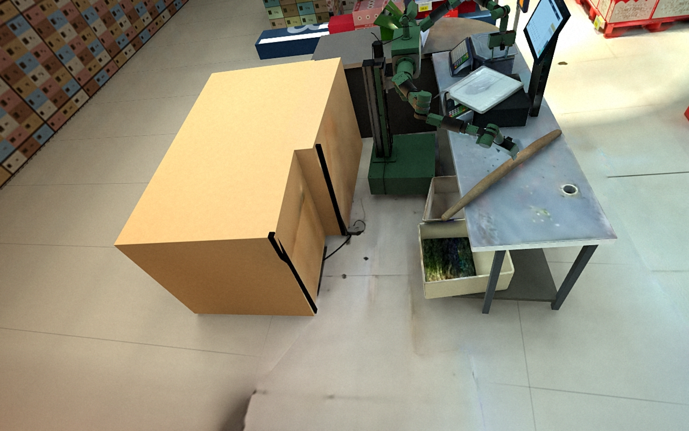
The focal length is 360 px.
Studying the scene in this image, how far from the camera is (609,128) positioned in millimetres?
3018

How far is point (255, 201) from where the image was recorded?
196.7 cm

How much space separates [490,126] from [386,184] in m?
1.309

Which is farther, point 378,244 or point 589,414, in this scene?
point 378,244

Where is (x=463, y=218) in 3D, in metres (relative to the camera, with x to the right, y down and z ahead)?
(0.775, 0.019, 2.359)

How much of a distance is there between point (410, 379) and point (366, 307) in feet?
1.728

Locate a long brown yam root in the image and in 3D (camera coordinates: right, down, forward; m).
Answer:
[528,151], at (0.953, -0.331, 1.873)

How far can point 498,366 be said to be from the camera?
205.1 centimetres

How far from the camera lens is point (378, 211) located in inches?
115.42

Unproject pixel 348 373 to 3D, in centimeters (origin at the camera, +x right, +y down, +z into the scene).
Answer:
(2.4, 95.2, 218.5)

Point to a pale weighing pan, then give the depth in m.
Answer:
(459, 100), 2.106 m

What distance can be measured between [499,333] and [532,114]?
130.9cm

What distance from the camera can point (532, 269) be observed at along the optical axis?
2.236 m

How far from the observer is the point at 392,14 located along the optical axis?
9.919 feet

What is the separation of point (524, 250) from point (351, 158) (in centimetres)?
148.8

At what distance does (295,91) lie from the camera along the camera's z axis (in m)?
2.614

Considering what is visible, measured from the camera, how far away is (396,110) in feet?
10.710

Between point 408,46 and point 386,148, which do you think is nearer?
point 408,46
